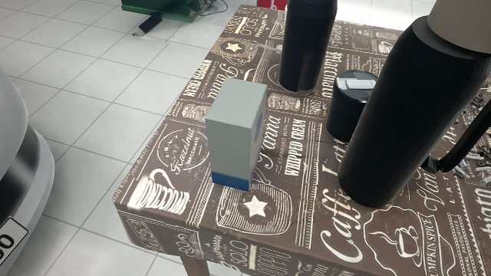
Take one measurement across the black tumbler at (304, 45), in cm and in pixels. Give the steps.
Real size ≈ 8.2 cm
Endpoints: (283, 43), (326, 48)
Apparent size = √((326 - 283)² + (48 - 43)²) = 43 px
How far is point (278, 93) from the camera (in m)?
0.62
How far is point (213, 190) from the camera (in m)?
0.47
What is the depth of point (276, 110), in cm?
58.7
